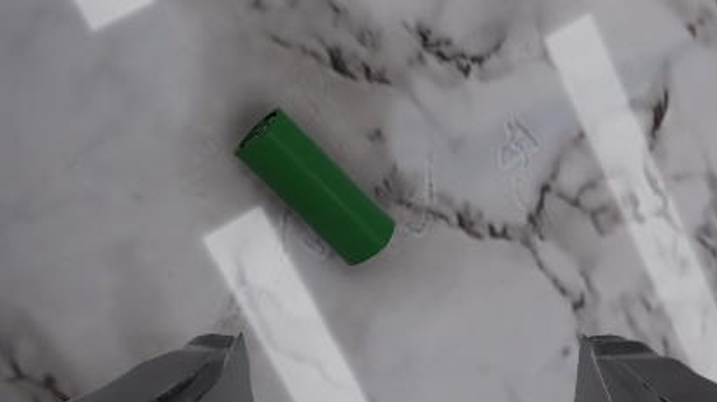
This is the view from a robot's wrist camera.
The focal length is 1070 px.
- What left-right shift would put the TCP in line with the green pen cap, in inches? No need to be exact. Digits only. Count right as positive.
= -1
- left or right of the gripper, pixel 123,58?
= left
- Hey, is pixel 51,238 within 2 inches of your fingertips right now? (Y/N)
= N
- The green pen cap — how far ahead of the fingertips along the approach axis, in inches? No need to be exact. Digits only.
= 3
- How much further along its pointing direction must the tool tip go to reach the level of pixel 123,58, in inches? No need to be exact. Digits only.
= 3
